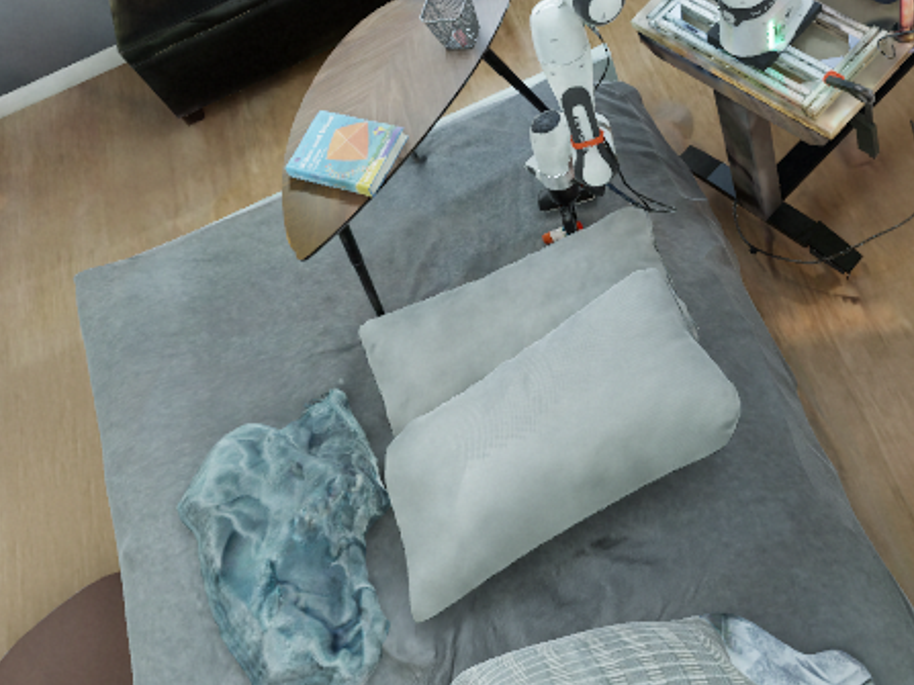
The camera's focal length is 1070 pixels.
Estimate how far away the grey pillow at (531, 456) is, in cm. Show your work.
True size ≈ 75.4 cm
Endpoints: (403, 541), (700, 345)
Size in pixels = sqrt((700 - 403)^2 + (541 - 345)^2) = 356 px
Depth = focal length * true size / size in pixels = 1070 * 75.4 / 356 = 226.6 cm
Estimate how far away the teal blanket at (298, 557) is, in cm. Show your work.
True size ≈ 40.2 cm
Endpoints: (206, 592), (367, 531)
Size in pixels = sqrt((367 - 206)^2 + (592 - 531)^2) = 172 px
Depth = focal length * true size / size in pixels = 1070 * 40.2 / 172 = 250.1 cm
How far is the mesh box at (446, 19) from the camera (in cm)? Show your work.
True size ≈ 11.2 cm
Endpoints: (425, 25), (474, 12)
Size in pixels = sqrt((474 - 425)^2 + (25 - 12)^2) = 51 px
Depth = focal length * true size / size in pixels = 1070 * 11.2 / 51 = 235.0 cm
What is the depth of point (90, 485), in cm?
333.6
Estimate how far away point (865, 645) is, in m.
2.083
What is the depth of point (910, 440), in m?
2.731
